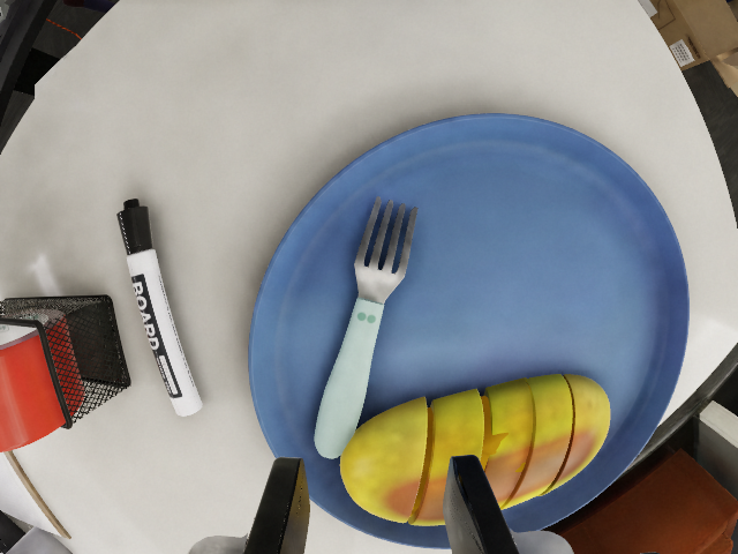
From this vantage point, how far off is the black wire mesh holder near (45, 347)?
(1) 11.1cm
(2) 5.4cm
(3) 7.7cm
1

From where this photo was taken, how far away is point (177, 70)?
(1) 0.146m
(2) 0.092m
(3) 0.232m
1

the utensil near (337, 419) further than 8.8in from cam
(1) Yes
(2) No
2

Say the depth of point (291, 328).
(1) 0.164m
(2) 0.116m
1

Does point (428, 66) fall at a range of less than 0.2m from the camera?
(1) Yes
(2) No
1

